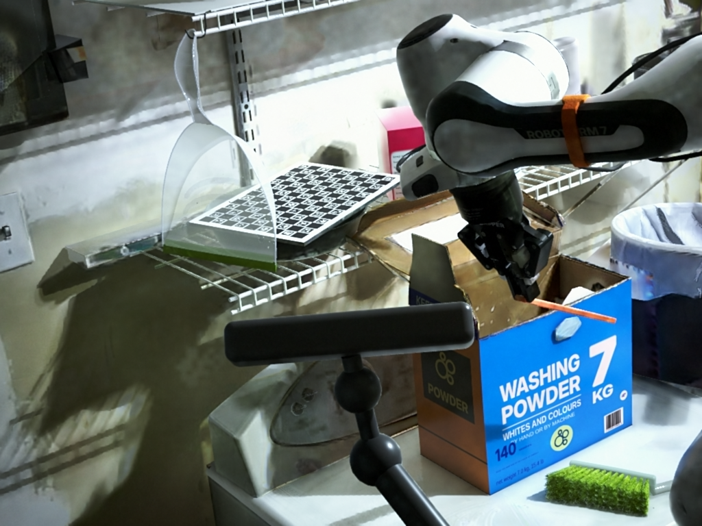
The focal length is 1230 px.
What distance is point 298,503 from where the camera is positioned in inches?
68.10

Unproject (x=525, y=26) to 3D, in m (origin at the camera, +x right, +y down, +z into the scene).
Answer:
(0.336, -0.457, 2.371)

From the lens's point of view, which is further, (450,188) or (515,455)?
(515,455)

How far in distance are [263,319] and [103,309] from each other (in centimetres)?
112.1

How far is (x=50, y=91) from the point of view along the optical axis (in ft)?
5.651

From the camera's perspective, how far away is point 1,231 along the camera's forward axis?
70.49 inches

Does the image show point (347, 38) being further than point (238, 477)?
Yes

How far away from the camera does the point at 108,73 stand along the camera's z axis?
1849mm

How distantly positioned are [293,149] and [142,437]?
54.6 centimetres

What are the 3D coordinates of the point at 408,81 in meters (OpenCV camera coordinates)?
(0.061, -0.193, 1.308)

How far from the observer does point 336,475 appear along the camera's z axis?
1789 millimetres

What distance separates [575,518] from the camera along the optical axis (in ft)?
5.340

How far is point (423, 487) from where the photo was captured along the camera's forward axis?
1.735 m

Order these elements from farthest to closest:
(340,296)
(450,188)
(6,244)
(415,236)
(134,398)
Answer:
1. (340,296)
2. (134,398)
3. (6,244)
4. (415,236)
5. (450,188)

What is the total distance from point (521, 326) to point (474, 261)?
0.156 m

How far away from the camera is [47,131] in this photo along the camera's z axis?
1809mm

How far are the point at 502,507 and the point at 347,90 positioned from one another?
0.815m
